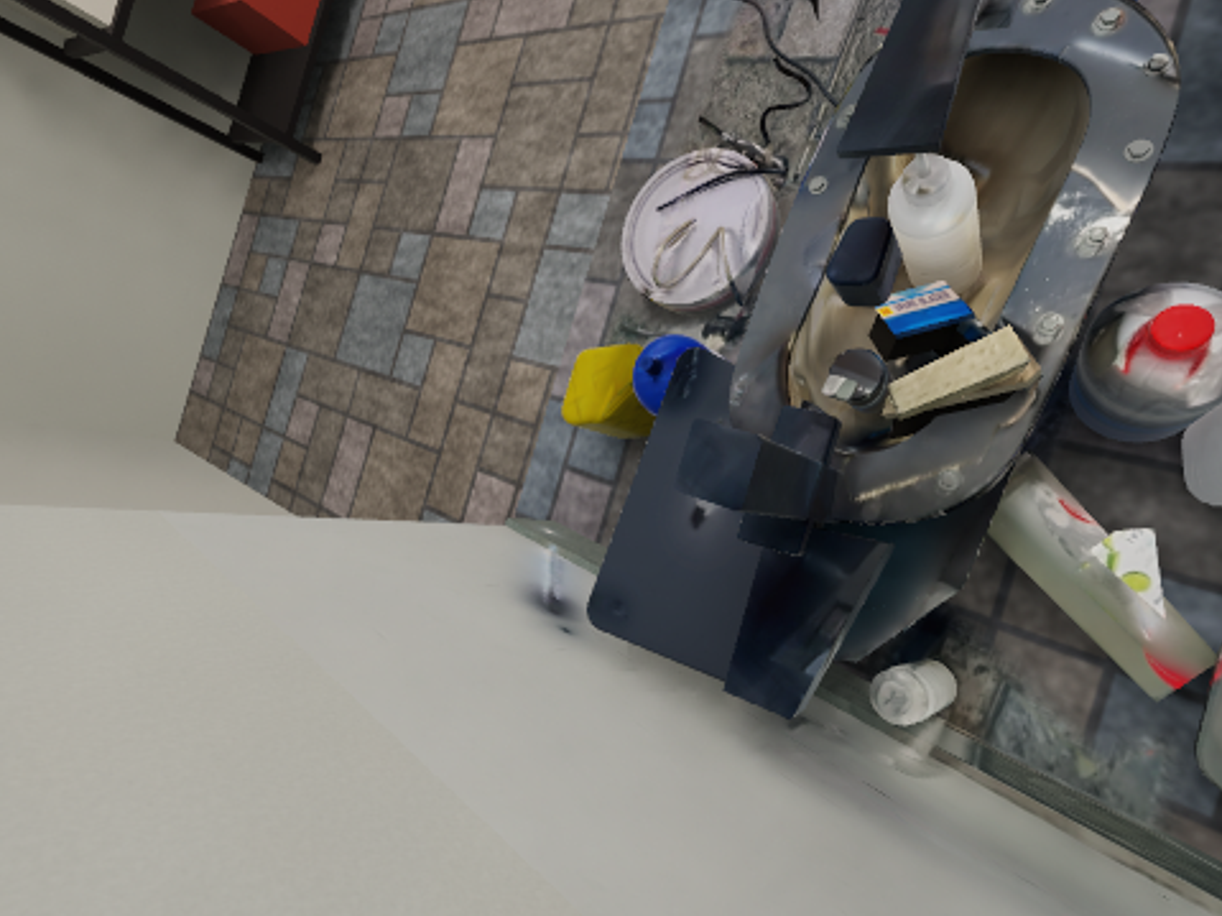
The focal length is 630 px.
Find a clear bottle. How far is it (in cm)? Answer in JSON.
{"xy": [1111, 396], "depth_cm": 60.4}
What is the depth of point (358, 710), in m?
0.42
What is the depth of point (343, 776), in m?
0.36
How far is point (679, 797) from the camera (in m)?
0.46
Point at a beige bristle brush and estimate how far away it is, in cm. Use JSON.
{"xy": [980, 363], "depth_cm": 43.6}
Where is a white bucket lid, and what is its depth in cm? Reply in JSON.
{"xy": [748, 264], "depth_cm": 96.9}
